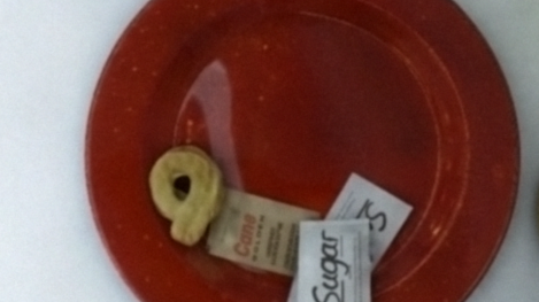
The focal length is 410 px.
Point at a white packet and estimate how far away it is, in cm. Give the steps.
Location: (329, 263)
Edge pixels: (298, 273), (369, 273)
Apparent span = 369 - 298 = 71 px
Real span: about 3.9 cm
Distance from the camera = focal length * real span / apparent span = 410 * 3.9 / 71 = 22.5 cm
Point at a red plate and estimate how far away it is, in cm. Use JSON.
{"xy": [374, 56], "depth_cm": 25.2}
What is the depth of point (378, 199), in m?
0.236
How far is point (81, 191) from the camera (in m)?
0.234
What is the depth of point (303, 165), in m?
0.239
